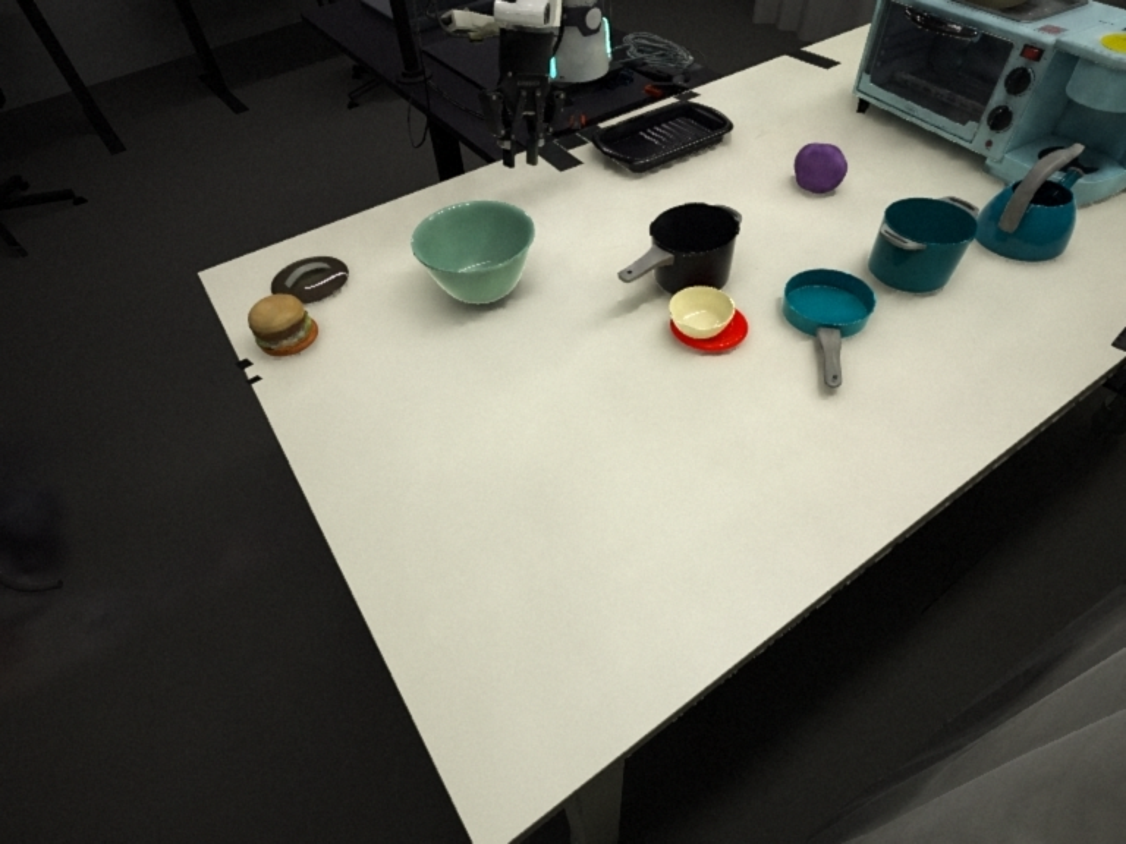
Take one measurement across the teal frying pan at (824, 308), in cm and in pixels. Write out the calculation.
Real size ~ 9.6 cm
Opposite edges: (781, 304), (851, 335)
Size in pixels = sqrt((851 - 781)**2 + (335 - 304)**2) = 77 px
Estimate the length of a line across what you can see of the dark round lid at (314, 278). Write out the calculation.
Real size ~ 11.3 cm
Opposite edges: (271, 287), (348, 272)
Size in pixels = sqrt((348 - 271)**2 + (287 - 272)**2) = 78 px
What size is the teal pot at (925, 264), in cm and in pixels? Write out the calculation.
Real size ~ 13.7 cm
Opposite edges: (906, 291), (939, 197)
Size in pixels = sqrt((939 - 906)**2 + (291 - 197)**2) = 100 px
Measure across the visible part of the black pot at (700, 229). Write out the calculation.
Real size ~ 13.1 cm
Opposite edges: (669, 292), (689, 202)
Size in pixels = sqrt((689 - 669)**2 + (292 - 202)**2) = 92 px
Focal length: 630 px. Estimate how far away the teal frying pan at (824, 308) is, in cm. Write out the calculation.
Depth = focal length * real size / size in pixels = 630 * 9.6 / 77 = 78.5 cm
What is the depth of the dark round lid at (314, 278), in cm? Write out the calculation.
Depth = focal length * real size / size in pixels = 630 * 11.3 / 78 = 91.3 cm
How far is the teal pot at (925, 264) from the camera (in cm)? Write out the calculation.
Depth = focal length * real size / size in pixels = 630 * 13.7 / 100 = 86.3 cm
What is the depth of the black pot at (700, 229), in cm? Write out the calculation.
Depth = focal length * real size / size in pixels = 630 * 13.1 / 92 = 89.7 cm
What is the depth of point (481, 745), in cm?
52.3
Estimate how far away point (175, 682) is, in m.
1.345
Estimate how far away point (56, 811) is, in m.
1.199
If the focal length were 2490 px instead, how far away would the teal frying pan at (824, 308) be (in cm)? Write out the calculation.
Depth = focal length * real size / size in pixels = 2490 * 9.6 / 77 = 310.4 cm
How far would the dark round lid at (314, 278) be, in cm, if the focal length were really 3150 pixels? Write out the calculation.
Depth = focal length * real size / size in pixels = 3150 * 11.3 / 78 = 456.3 cm
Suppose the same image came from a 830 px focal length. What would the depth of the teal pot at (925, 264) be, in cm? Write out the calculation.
Depth = focal length * real size / size in pixels = 830 * 13.7 / 100 = 113.7 cm
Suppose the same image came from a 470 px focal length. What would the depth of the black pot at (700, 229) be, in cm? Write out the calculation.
Depth = focal length * real size / size in pixels = 470 * 13.1 / 92 = 66.9 cm
